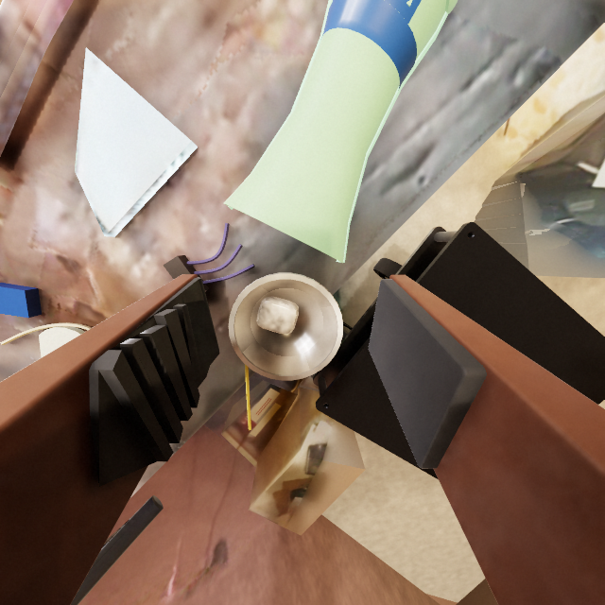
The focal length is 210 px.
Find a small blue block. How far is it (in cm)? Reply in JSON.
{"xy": [19, 301], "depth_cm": 7.4}
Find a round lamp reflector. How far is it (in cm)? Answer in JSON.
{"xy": [282, 319], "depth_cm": 7.3}
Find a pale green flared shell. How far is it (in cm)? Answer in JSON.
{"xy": [323, 142], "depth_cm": 5.7}
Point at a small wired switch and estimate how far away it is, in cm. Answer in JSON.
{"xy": [180, 267], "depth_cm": 7.1}
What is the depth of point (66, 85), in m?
0.063
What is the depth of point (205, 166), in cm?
6.9
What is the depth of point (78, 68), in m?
0.062
